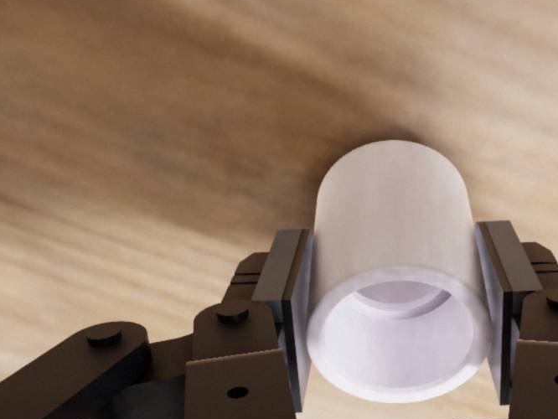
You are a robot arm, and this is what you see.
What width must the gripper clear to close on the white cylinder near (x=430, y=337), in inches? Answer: 1.3 inches
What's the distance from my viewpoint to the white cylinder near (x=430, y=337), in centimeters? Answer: 15.4 centimeters
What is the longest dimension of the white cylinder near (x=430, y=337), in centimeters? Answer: 5.4 centimeters
